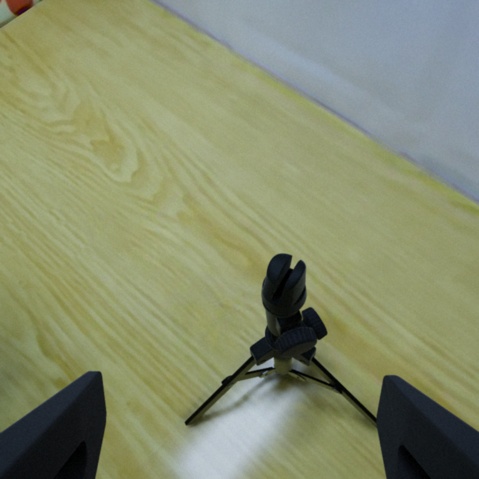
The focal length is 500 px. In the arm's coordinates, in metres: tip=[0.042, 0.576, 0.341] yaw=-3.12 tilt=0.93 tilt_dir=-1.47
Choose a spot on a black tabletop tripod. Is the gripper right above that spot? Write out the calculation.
Black tabletop tripod: pixel (289, 342)
Going straight down, the gripper lands at: (275, 472)
Error right in the picture ≈ 0.012 m
Error up in the picture ≈ 0.055 m
Picture right, in the arm's axes = (cos(yaw), sin(yaw)) = (cos(-3.12), sin(-3.12)) = (-1.000, -0.022)
Picture up, in the arm's axes = (-sin(yaw), cos(yaw)) = (0.022, -1.000)
Move = error right * picture right + error up * picture up = 0.012 * (-1.000, -0.022) + 0.055 * (0.022, -1.000) = (-0.011, -0.055) m
New position = tip + move = (0.042, 0.576) + (-0.011, -0.055) = (0.031, 0.521) m
Distance to move = sqrt((-0.011)^2 + (-0.055)^2) = 0.056 m
Lined up (within 0.02 m)? 0.056 >= 0.02, so no
